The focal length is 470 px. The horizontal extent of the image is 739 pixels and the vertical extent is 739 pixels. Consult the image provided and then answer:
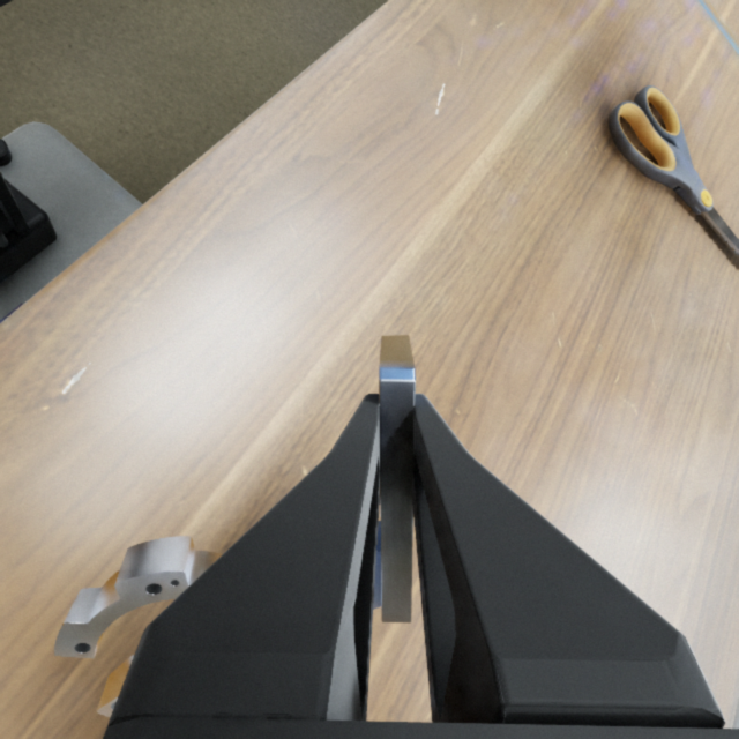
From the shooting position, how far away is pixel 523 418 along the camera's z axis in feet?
0.93

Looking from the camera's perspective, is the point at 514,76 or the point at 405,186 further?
the point at 514,76

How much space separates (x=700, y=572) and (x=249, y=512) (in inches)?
12.02

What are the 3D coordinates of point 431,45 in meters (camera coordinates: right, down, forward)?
(0.041, -0.213, 0.311)

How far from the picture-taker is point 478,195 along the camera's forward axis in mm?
303

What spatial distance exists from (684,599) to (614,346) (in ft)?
0.56

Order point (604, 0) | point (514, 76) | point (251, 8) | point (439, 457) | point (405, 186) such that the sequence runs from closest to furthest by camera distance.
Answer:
point (439, 457)
point (405, 186)
point (514, 76)
point (604, 0)
point (251, 8)

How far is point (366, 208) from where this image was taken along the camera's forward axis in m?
0.27

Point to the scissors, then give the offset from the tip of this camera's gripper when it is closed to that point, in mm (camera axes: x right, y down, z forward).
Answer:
(672, 141), offset (240, -196, 266)

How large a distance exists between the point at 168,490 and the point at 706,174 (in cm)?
49.2

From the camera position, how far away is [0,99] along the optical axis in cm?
99.3

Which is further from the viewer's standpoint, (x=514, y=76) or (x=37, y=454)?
(x=514, y=76)

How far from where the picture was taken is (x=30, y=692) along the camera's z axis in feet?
0.56

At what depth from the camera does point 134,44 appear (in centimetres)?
113.2

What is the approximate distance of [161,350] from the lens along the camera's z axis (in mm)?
209

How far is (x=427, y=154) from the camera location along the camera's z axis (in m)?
0.29

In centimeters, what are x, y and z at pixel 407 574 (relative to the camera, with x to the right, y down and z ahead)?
(1.0, 5.2, 12.1)

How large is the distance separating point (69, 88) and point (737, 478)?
137.0cm
